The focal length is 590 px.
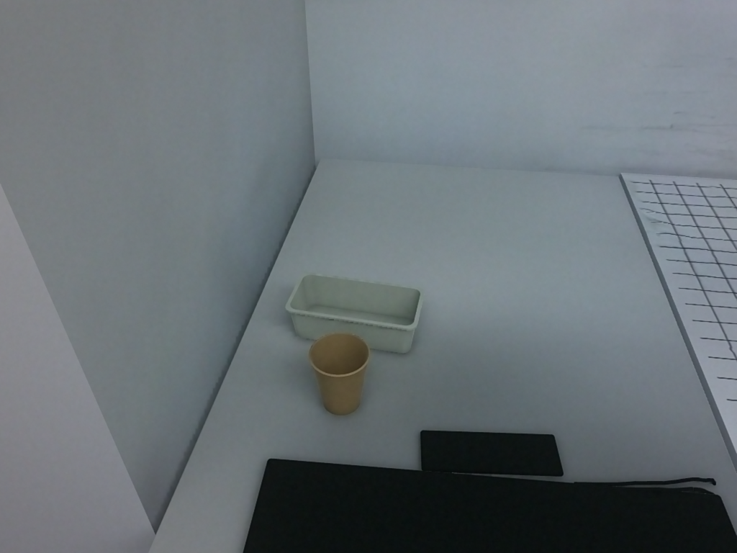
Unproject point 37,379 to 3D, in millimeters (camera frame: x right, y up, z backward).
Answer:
(-298, -93, -531)

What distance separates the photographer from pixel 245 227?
913 millimetres

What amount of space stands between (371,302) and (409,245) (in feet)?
0.676

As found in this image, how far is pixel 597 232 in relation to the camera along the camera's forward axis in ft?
3.665

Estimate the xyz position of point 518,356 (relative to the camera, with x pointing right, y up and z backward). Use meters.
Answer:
(0.220, -0.117, -0.864)

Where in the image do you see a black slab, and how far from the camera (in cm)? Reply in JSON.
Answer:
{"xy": [480, 455], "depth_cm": 72.1}

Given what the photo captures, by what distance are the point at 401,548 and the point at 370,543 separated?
3.3 cm

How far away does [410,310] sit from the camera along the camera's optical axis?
0.911 meters

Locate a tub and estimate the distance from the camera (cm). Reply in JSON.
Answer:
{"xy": [376, 302], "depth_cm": 91.7}

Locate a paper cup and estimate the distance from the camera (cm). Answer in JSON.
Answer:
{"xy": [338, 374], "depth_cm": 80.7}

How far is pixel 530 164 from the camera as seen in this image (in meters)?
1.303

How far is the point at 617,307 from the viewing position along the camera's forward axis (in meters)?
0.947

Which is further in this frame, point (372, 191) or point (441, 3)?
point (372, 191)

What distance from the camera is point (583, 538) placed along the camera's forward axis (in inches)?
24.96

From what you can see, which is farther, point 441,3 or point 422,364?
point 441,3

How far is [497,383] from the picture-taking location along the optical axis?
0.822m

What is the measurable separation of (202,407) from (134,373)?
211 millimetres

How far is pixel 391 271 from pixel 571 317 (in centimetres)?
30.4

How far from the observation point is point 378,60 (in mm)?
1209

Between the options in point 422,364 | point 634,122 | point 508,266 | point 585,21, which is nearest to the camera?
point 422,364
